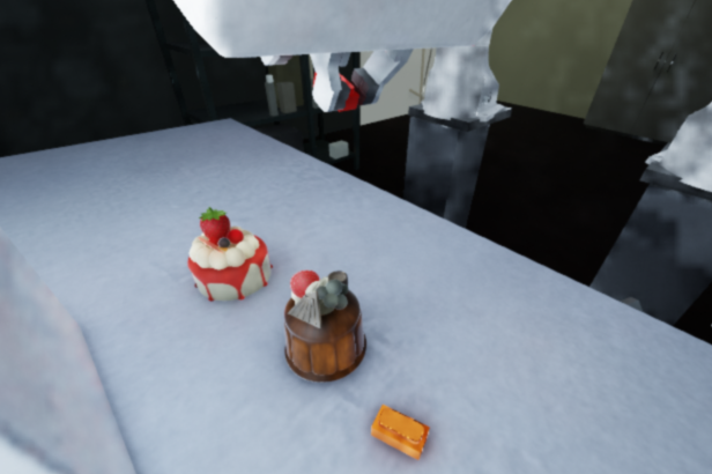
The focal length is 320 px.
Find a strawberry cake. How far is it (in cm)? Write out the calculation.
Position in the image: (214, 267)
Endpoints: (219, 300), (240, 226)
Span in the image = √((240 − 219)² + (300 − 226)²) = 77 px
Actual span ≈ 6.8 cm
Depth = focal length × actual span ÷ span in the image = 320 × 6.8 ÷ 77 = 28.3 cm
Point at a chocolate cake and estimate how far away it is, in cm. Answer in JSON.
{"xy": [313, 324], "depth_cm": 20.0}
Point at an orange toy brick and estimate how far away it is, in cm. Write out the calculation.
Position in the image: (402, 435)
Endpoints: (374, 418), (424, 443)
Span in the image = √((424 − 374)² + (443 − 418)²) = 56 px
Actual span ≈ 3.2 cm
Depth = focal length × actual span ÷ span in the image = 320 × 3.2 ÷ 56 = 18.3 cm
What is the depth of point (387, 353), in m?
0.245
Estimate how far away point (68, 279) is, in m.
0.295
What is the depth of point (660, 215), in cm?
52.3
